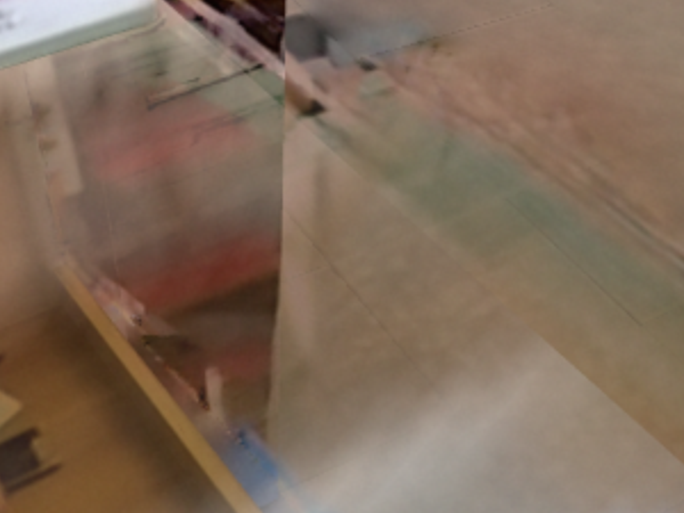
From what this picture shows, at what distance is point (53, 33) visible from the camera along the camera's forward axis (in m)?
0.452

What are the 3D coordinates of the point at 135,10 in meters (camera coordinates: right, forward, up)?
(-0.090, 0.470, 0.107)

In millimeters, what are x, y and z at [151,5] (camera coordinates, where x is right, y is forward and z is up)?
(-84, 475, 110)

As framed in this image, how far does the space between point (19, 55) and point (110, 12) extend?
0.043 m

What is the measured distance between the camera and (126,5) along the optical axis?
0.467 meters

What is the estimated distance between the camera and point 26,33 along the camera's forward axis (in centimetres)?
44.6

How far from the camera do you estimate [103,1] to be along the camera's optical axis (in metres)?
0.464

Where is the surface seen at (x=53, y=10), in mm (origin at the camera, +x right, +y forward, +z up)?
(-122, 457, 104)

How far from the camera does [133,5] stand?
46.8 centimetres

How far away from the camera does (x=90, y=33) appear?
0.463m

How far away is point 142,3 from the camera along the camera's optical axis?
47.0cm

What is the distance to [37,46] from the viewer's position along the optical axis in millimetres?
451

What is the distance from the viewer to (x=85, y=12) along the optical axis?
459mm
